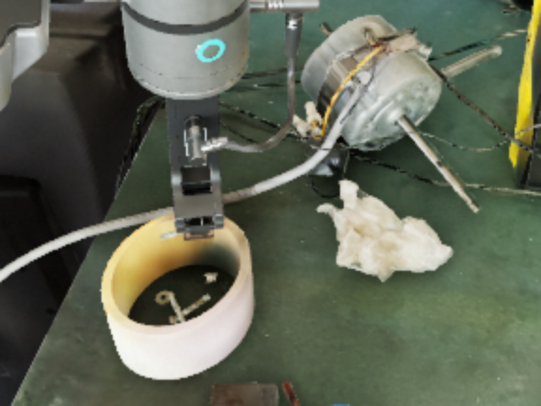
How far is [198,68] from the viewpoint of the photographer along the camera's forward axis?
409 millimetres

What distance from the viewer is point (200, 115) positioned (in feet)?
1.461

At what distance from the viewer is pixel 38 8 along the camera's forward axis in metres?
0.361

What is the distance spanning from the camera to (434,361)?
1.828 feet

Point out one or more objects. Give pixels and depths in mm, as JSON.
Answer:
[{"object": "masking tape roll", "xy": [181, 343], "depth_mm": 544}, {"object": "crumpled white tissue", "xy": [382, 245], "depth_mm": 575}]

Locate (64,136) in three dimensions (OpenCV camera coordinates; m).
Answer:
(-0.201, -0.069, 0.942)

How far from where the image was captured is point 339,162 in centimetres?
64.4

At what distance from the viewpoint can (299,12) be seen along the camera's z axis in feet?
1.386

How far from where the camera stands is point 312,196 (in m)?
0.647

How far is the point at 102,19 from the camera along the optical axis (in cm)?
92.9

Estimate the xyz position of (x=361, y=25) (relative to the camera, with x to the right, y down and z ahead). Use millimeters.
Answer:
(63, -124, 620)
